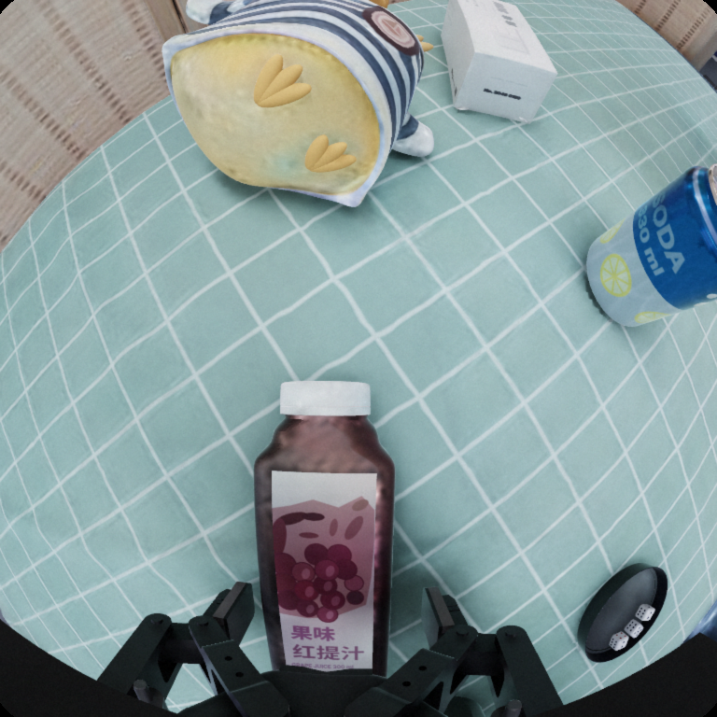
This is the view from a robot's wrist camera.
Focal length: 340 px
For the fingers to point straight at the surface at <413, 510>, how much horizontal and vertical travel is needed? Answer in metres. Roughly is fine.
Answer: Go 0.04 metres to the right and 0.05 metres up.
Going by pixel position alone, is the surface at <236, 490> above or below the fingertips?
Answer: In the image, the surface at <236, 490> is above the fingertips.
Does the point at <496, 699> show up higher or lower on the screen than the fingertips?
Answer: In the picture, the point at <496, 699> appears lower than the fingertips.
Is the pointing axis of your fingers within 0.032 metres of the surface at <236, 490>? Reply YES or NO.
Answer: NO
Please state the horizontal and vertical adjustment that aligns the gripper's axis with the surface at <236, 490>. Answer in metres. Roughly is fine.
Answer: Aligning the claw with the surface at <236, 490> in the gripper's frame takes 0.05 metres to the left and 0.05 metres up.
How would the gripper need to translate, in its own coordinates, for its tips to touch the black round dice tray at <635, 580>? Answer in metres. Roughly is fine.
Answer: 0.21 metres to the right, 0.04 metres down and 0.01 metres forward in the gripper frame.
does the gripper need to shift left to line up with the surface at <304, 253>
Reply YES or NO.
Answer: YES
